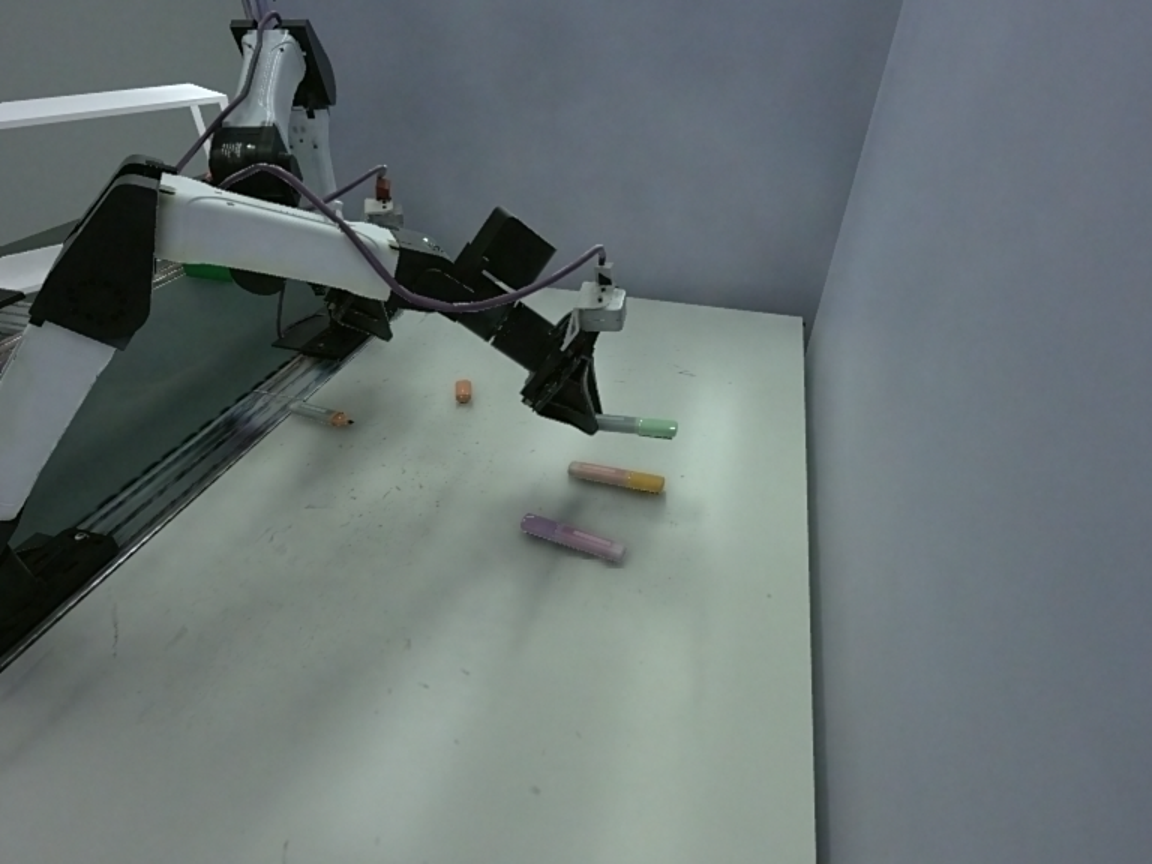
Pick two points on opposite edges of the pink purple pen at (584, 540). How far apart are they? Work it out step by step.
True span ≈ 8.0 cm
Opposite edges: (555, 531), (625, 554)
Span in the image = √((625 - 555)² + (554 - 531)²) = 74 px
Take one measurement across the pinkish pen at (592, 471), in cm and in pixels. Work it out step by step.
True span ≈ 7.8 cm
Opposite edges: (568, 467), (629, 478)
Span in the image = √((629 - 568)² + (478 - 467)²) = 62 px
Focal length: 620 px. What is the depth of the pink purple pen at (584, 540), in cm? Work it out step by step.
Depth = focal length · true span / span in the image = 620 · 8.0 / 74 = 67.0 cm
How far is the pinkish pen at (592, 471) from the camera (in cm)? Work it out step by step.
Depth = focal length · true span / span in the image = 620 · 7.8 / 62 = 78.0 cm
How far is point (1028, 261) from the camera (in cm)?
32.0
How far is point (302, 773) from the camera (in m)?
0.49
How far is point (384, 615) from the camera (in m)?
0.61
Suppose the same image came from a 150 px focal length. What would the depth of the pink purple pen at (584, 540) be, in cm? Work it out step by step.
Depth = focal length · true span / span in the image = 150 · 8.0 / 74 = 16.2 cm
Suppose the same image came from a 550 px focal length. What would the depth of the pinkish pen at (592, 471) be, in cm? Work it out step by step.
Depth = focal length · true span / span in the image = 550 · 7.8 / 62 = 69.2 cm
